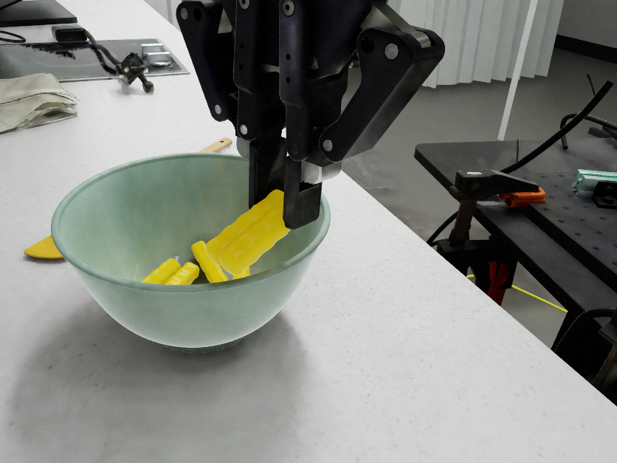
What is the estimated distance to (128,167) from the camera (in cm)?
35.5

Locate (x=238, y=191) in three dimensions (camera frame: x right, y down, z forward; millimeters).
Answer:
(-54, -31, 386)

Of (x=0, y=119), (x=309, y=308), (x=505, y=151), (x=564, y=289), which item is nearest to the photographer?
(x=309, y=308)

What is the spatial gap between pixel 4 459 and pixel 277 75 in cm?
23.6

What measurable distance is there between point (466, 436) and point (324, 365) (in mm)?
90

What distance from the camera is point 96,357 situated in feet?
1.04

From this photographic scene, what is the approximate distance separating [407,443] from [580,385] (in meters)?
0.13

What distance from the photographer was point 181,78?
86.3 centimetres

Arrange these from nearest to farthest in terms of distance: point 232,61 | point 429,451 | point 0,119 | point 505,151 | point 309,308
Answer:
point 232,61 < point 429,451 < point 309,308 < point 0,119 < point 505,151

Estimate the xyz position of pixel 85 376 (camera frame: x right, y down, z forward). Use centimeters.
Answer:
(-13.5, 8.8, 30.2)

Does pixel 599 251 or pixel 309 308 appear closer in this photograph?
pixel 309 308

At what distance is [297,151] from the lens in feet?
0.73

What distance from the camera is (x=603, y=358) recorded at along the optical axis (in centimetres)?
57.3

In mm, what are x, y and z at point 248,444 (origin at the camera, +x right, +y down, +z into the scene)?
(-32, 114, 272)

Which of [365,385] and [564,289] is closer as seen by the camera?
[365,385]

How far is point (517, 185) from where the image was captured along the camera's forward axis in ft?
1.86

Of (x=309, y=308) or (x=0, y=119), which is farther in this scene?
(x=0, y=119)

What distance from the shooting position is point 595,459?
0.28m

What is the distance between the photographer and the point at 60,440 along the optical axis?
0.27m

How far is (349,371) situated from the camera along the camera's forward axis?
1.054 feet

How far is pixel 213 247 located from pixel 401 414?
0.15 metres

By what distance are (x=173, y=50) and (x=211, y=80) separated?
88.6 cm

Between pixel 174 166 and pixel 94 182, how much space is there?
6.2 cm
